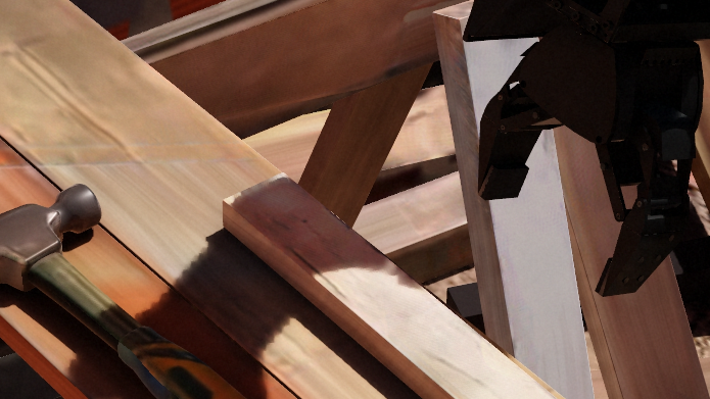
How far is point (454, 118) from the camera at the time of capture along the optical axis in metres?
2.093

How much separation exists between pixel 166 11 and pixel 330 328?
3.871 feet

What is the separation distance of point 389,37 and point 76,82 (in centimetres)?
29.9

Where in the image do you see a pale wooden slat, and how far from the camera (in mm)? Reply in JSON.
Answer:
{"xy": [371, 310], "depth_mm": 1713}

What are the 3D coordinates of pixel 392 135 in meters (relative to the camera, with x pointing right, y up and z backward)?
(0.032, 0.055, -2.481)

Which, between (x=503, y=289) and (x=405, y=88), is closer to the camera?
(x=503, y=289)

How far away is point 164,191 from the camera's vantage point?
6.030 feet

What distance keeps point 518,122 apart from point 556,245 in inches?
23.21

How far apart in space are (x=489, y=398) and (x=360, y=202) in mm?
941

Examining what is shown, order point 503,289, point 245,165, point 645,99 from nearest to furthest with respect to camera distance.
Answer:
point 645,99, point 245,165, point 503,289

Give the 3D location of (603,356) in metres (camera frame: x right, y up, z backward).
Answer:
(0.191, -0.121, -2.214)

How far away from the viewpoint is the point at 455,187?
9.304 feet

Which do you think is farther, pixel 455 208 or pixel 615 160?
pixel 455 208

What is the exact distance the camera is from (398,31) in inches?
84.05

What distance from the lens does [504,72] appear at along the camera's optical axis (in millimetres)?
2070

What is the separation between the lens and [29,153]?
186.7 centimetres

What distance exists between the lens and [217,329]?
1735mm

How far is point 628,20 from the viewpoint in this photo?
4.782ft
